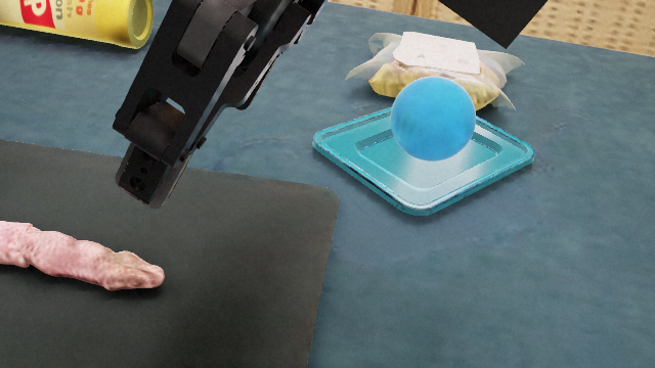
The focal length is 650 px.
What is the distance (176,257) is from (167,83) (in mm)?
193

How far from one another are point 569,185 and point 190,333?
0.306 m

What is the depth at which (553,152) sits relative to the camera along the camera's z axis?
0.526 metres

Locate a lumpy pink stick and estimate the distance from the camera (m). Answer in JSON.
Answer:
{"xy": [52, 259], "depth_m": 0.346}

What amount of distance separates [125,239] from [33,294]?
6.1 cm

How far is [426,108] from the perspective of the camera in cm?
45.2

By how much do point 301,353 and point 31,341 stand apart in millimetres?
132

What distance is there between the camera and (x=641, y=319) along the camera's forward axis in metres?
0.374

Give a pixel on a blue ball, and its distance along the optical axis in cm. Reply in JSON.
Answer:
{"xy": [443, 126], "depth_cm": 45.2}

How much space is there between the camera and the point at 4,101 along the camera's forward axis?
512mm

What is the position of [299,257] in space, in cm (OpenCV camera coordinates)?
(-1.7, 4.4, 38.7)

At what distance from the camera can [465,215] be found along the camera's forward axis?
0.443 m

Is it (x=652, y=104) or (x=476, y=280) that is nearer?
(x=476, y=280)

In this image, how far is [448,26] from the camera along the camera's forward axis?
0.749m

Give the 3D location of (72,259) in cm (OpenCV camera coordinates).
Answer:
(-13.7, 4.0, 34.8)

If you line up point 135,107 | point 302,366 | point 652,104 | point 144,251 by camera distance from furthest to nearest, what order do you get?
point 652,104 > point 144,251 > point 302,366 > point 135,107

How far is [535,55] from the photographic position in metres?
0.698

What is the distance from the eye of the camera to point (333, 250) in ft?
1.309

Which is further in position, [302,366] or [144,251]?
[144,251]
